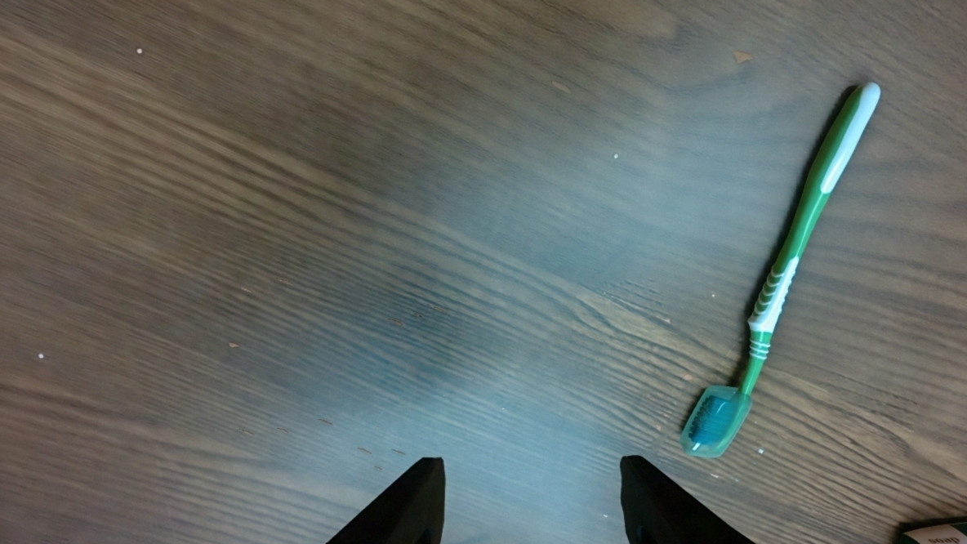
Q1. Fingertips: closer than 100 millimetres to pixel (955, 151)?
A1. nope

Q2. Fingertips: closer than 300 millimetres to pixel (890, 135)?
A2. yep

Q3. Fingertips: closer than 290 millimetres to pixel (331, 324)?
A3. yep

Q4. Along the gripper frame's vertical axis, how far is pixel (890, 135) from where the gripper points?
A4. up 79 millimetres

